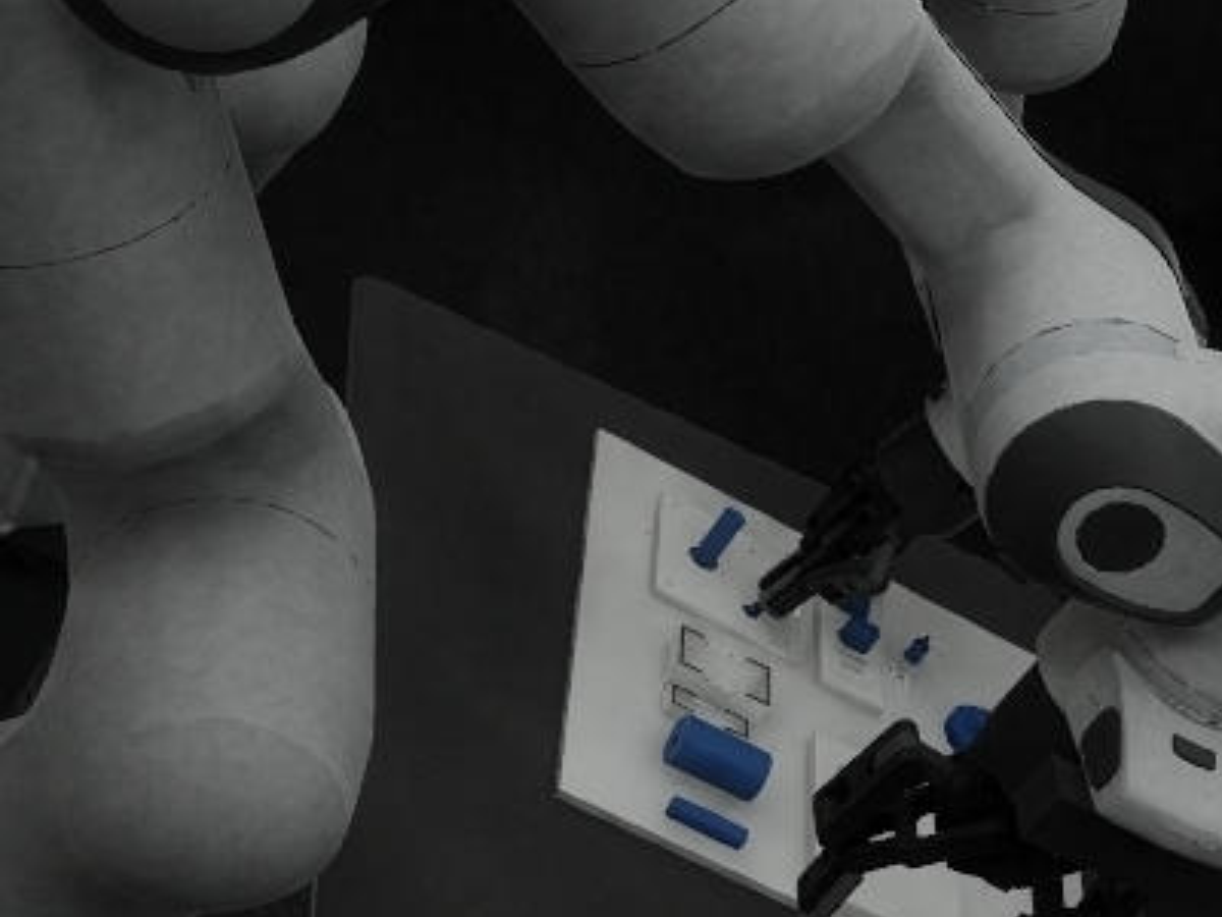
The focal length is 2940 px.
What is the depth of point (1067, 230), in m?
1.117
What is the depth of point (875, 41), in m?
0.931
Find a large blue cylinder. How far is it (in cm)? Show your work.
Pixel: (685, 753)
Endpoints: (669, 734), (764, 782)
Span in the image = sqrt((764 - 669)**2 + (782 - 734)**2) = 106 px
Physical span ~ 6.4 cm
Distance from the camera = focal length * physical span / span in the image = 2940 * 6.4 / 106 = 177.5 cm
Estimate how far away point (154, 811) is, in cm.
98.0
